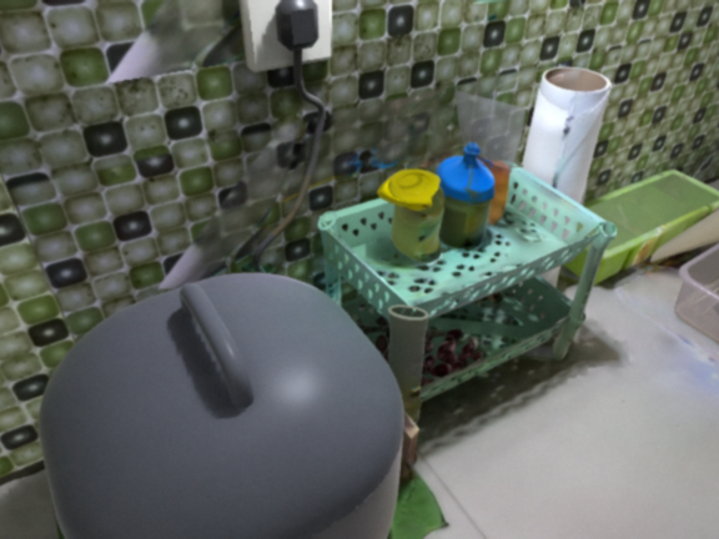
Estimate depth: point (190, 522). Approx. 37cm
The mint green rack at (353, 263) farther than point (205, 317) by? Approx. 16cm
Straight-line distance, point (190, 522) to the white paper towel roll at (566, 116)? Approx. 56cm
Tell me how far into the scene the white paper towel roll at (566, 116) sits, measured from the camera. Approx. 65cm
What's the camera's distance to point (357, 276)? Approx. 59cm
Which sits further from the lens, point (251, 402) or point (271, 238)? Point (271, 238)
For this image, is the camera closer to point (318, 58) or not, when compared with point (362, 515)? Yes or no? No
